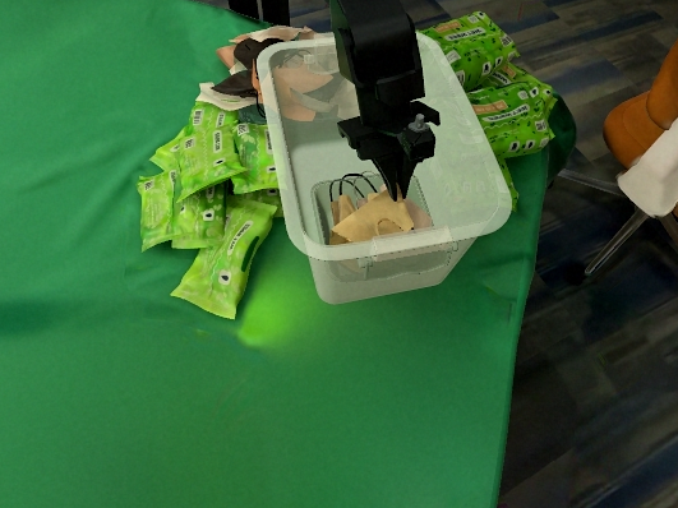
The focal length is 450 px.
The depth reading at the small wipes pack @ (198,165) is 61.0 centimeters.
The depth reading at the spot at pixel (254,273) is 61.9 centimeters.
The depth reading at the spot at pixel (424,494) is 50.0 centimeters.
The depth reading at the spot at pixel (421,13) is 210.0 centimeters.
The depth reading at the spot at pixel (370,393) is 54.9 centimeters.
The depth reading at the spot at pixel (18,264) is 61.5 centimeters.
